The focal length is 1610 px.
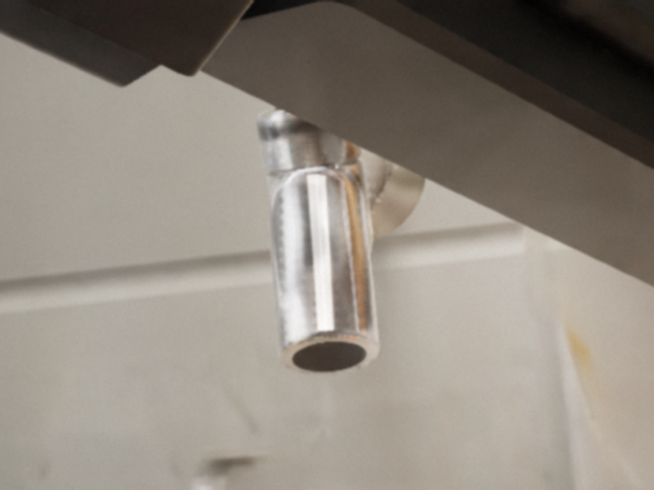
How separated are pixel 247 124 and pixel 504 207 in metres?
0.24

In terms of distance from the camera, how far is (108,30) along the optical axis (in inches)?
6.23

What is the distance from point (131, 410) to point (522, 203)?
0.28 metres

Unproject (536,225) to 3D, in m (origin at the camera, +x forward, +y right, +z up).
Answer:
(0.229, 0.030, 0.003)

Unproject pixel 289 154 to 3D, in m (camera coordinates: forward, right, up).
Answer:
(0.360, -0.008, 0.020)

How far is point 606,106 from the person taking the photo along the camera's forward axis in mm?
183

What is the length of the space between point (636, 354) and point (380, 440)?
0.259 feet

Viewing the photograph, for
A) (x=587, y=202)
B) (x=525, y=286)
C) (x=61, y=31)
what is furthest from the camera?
(x=525, y=286)

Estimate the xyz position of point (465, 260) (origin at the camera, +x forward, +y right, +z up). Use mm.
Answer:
(465, 40, -5)

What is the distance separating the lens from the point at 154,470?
1.588 ft

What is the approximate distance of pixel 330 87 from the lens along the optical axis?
0.19 meters

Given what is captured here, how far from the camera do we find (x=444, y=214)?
18.22 inches

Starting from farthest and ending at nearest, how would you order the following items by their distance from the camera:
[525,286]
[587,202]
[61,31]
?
[525,286]
[587,202]
[61,31]

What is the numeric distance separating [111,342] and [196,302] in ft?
0.09

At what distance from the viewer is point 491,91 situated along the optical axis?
0.585ft

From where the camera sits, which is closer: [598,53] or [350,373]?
[598,53]

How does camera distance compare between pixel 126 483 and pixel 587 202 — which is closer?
pixel 587 202

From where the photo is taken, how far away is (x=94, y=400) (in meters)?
0.48

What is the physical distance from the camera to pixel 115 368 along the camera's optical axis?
0.48m

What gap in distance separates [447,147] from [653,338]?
10.85 inches

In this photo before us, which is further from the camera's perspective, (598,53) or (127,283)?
(127,283)

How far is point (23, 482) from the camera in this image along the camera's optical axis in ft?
1.60

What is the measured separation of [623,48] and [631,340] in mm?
293
